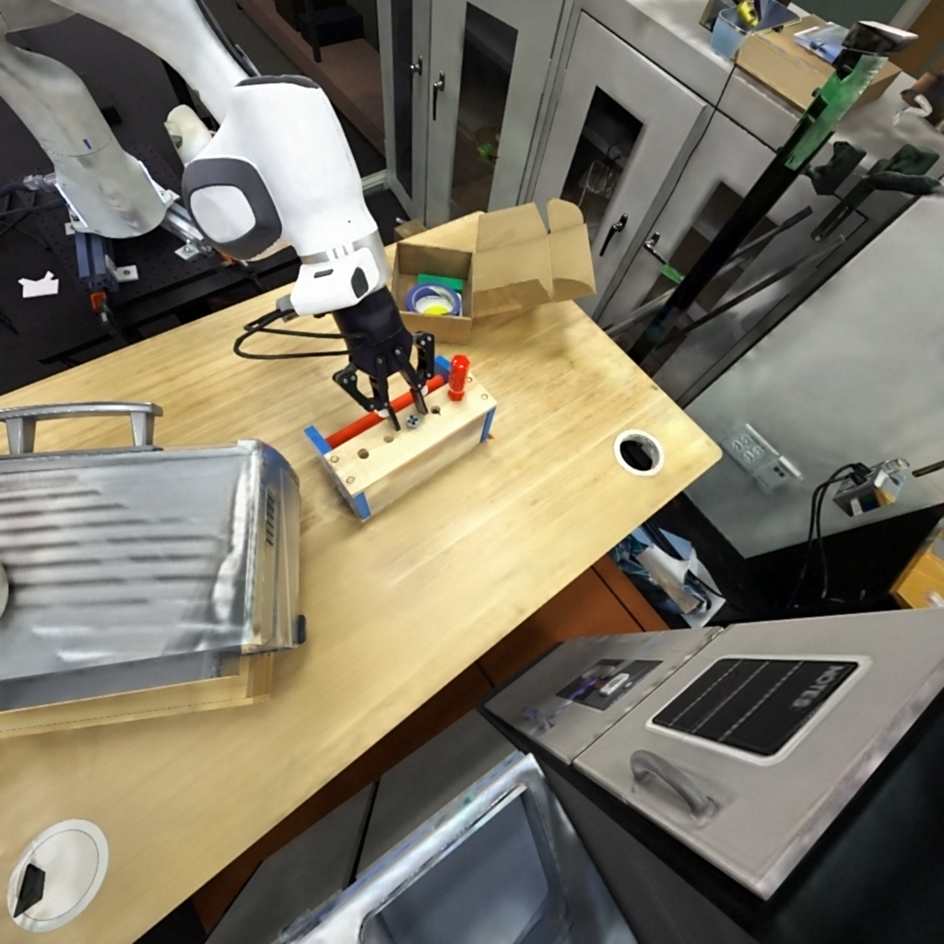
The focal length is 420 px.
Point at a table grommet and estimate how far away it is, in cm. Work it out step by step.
Position in the image: (655, 448)
Endpoints: (620, 434), (657, 471)
Size in the image = sqrt((657 - 620)**2 + (471 - 434)**2) = 52 px
Actual size ~ 9.3 cm
Distance from the camera = focal length * actual size / size in the image = 420 * 9.3 / 52 = 75.1 cm
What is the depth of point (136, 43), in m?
1.202
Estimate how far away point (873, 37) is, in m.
0.586
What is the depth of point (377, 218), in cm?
208.7
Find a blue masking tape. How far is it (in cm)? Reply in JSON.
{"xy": [450, 295], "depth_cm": 81.0}
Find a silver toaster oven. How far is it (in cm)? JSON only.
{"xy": [182, 582], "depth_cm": 36.1}
